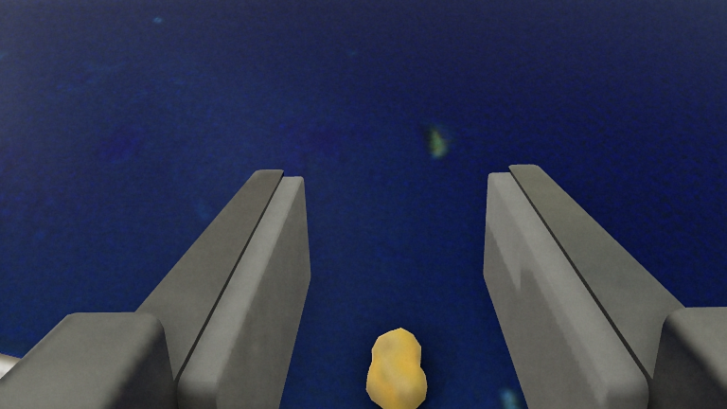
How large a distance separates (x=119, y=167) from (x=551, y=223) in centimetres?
11.3

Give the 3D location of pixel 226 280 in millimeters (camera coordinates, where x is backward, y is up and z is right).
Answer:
(-54, -7, -13)

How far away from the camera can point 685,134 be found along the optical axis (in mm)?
140

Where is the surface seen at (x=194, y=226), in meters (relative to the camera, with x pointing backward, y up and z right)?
(-0.128, -0.005, -0.038)

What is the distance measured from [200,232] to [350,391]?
0.165 ft

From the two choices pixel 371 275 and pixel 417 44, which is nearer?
pixel 371 275

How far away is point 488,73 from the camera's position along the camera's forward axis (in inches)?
6.22

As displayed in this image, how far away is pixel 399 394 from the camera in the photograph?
0.10m

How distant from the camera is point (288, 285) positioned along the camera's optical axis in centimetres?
7.1

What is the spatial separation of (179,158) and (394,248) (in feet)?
0.20

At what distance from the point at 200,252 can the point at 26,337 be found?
7.5 centimetres

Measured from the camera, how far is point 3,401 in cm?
3.0

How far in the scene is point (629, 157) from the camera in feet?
0.45

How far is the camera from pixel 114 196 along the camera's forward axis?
135mm

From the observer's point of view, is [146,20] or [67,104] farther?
[146,20]

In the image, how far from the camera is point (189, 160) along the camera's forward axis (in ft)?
0.46

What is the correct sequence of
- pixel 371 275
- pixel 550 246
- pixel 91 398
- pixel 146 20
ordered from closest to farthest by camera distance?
pixel 91 398, pixel 550 246, pixel 371 275, pixel 146 20

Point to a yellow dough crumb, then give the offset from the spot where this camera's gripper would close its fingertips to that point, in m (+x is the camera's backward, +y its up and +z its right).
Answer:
(396, 352), offset (-0.014, -0.023, 0.001)
